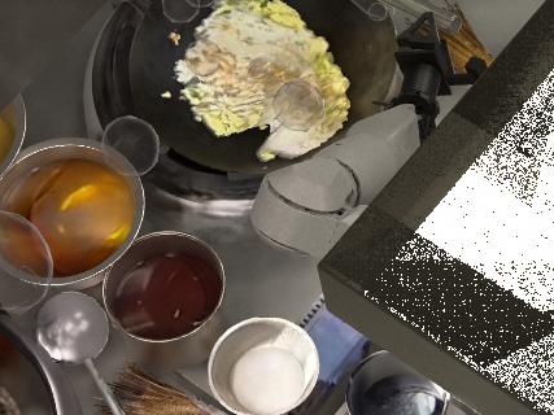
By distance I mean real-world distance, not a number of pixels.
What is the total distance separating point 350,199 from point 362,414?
59.3 centimetres

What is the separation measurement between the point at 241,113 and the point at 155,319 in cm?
40.2

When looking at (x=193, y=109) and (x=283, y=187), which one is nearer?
(x=283, y=187)

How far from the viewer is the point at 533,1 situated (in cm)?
379.6

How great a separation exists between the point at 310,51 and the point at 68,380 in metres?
0.696

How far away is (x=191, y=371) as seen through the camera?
11.356ft

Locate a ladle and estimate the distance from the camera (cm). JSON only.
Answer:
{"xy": [82, 326], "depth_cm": 354.3}

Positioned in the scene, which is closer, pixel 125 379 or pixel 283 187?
pixel 283 187

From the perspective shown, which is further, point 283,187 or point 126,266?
point 126,266

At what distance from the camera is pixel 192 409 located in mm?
3379

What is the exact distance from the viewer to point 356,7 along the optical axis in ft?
11.946

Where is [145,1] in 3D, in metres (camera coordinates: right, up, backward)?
(-0.227, 0.356, -3.700)

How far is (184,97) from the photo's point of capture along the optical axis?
362.6 cm

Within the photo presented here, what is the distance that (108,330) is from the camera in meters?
3.511

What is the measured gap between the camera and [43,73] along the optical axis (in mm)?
3820

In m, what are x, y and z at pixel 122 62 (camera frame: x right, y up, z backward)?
(-0.267, 0.250, -3.689)

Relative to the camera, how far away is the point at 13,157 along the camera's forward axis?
3.507 metres

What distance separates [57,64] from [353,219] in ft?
3.772
